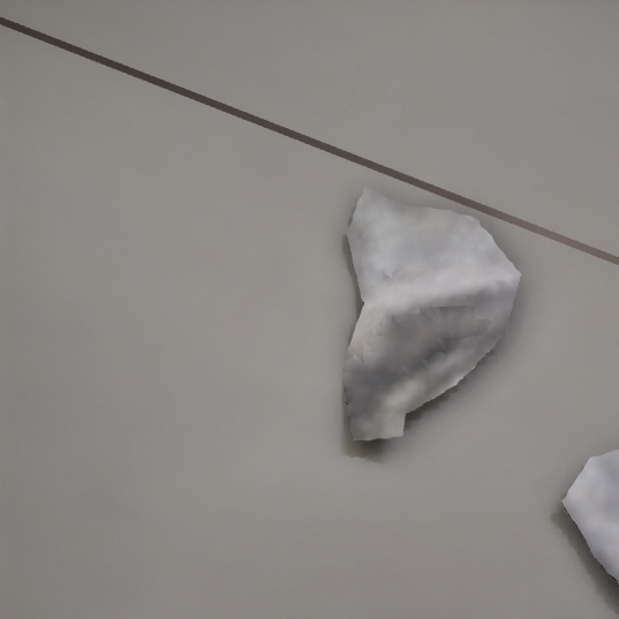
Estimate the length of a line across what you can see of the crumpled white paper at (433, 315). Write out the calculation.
Real size ≈ 4.9 cm
Edge pixels: (359, 314), (509, 318)
Apparent size = √((509 − 359)² + (318 − 314)²) = 150 px
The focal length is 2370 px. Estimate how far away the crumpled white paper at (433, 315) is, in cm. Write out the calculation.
Depth = focal length × real size / apparent size = 2370 × 4.9 / 150 = 77.4 cm
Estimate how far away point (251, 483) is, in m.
0.756
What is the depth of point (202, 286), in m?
0.791
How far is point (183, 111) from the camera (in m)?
0.826
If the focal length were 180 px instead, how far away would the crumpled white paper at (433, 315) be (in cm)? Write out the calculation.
Depth = focal length × real size / apparent size = 180 × 4.9 / 150 = 5.9 cm
